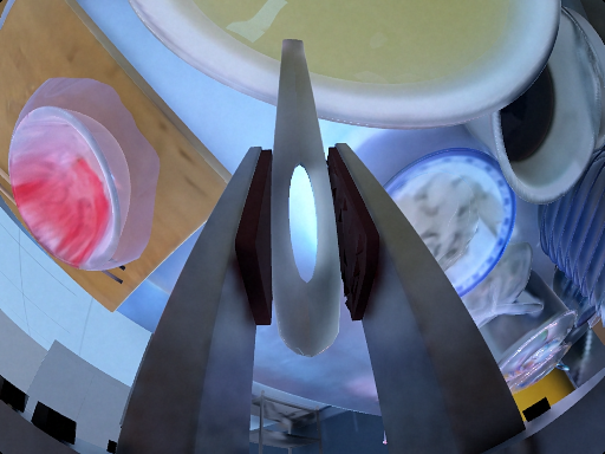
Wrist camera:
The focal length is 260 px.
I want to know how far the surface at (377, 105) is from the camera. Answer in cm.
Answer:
Approx. 9.6cm
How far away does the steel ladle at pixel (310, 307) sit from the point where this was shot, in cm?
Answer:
Approx. 5.3cm
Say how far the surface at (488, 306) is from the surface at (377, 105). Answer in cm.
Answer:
Approx. 28.3cm
